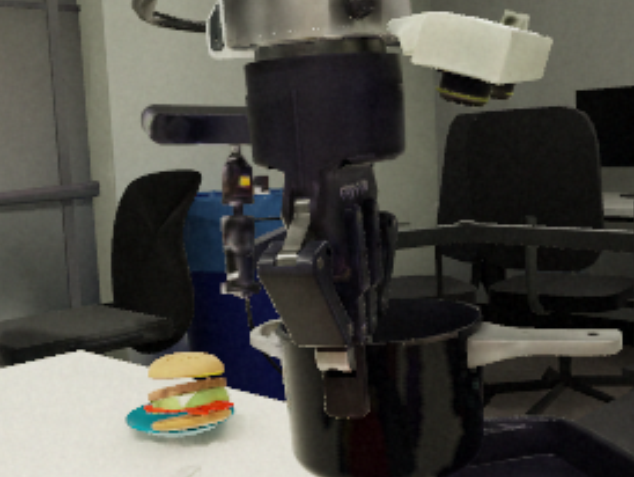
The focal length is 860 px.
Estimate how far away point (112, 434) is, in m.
0.762
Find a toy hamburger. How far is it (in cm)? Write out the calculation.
Position in the image: (172, 399)
Opposite edges: (153, 412), (231, 396)
Apparent size = √((231 − 153)² + (412 − 396)²) = 80 px
Physical size ≈ 6.8 cm
Depth = focal length × physical size / apparent size = 860 × 6.8 / 80 = 73.1 cm
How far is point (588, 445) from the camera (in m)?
0.613
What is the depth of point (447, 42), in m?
0.330
